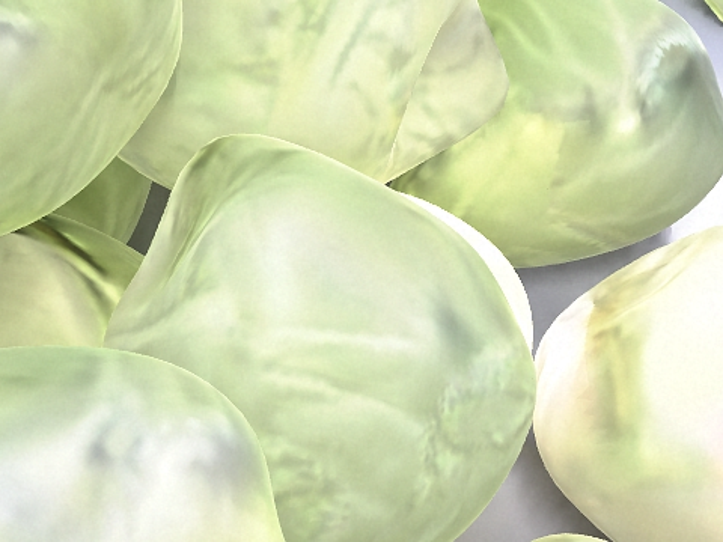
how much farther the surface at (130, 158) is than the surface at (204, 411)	14.2 cm
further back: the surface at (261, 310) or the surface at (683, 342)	the surface at (683, 342)
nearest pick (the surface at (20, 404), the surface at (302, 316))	the surface at (20, 404)
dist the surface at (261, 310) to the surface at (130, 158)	12.9 cm
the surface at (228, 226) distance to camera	43.7 cm
